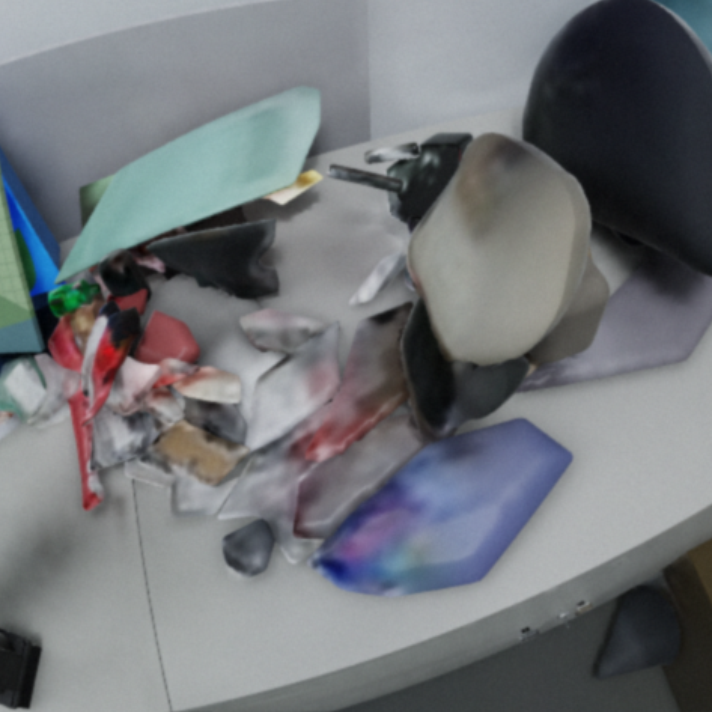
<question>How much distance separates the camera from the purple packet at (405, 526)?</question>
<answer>16.8 in.</answer>
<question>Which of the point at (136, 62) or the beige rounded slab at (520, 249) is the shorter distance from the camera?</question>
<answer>The beige rounded slab at (520, 249).</answer>
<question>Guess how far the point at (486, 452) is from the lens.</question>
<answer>17.5 in.</answer>
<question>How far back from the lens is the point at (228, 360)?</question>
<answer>21.0 in.</answer>
